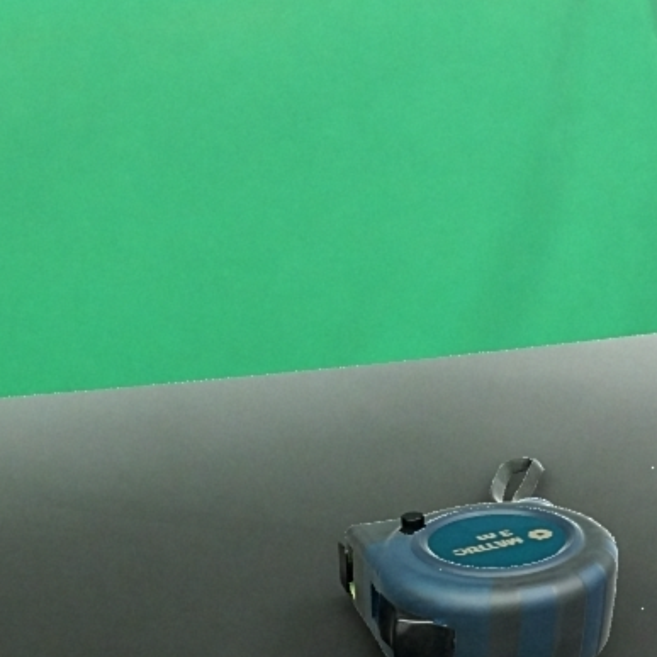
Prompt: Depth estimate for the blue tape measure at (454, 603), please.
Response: 4.7 in.

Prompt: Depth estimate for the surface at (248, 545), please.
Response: 8.6 in.

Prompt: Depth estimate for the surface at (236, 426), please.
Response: 14.7 in.

